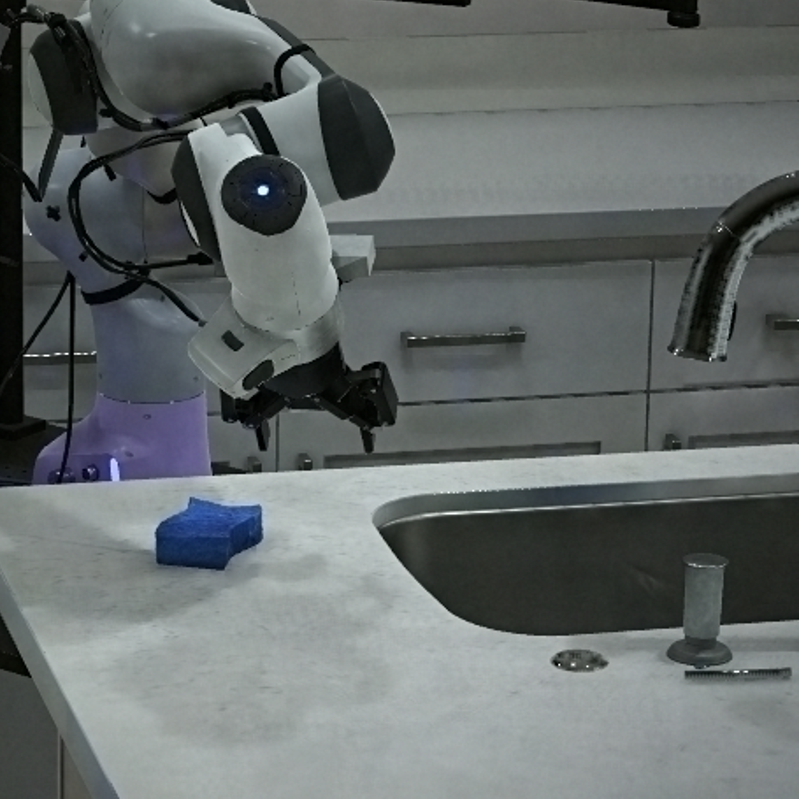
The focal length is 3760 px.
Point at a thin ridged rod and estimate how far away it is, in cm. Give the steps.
Position in the image: (729, 673)
Opposite edges: (683, 676), (791, 672)
Apparent size = √((791 - 683)² + (676 - 672)²) = 108 px
Real size ≈ 8.7 cm
Distance from the camera = focal length × real size / apparent size = 3760 × 8.7 / 108 = 302.9 cm
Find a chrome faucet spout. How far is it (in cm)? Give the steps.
Position in the image: (724, 273)
Opposite edges: (684, 358), (778, 175)
Apparent size = √((778 - 684)² + (358 - 175)²) = 206 px
Real size ≈ 16.2 cm
Distance from the camera = focal length × real size / apparent size = 3760 × 16.2 / 206 = 295.7 cm
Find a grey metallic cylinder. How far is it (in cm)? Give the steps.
Position in the image: (705, 564)
Opposite edges: (705, 553), (705, 639)
Apparent size = 639 - 553 = 86 px
Real size ≈ 6.9 cm
Distance from the camera = focal length × real size / apparent size = 3760 × 6.9 / 86 = 301.7 cm
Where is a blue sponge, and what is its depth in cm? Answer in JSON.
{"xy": [223, 532], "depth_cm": 324.7}
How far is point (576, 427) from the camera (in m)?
4.716
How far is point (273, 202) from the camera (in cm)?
297.6
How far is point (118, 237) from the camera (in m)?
3.721
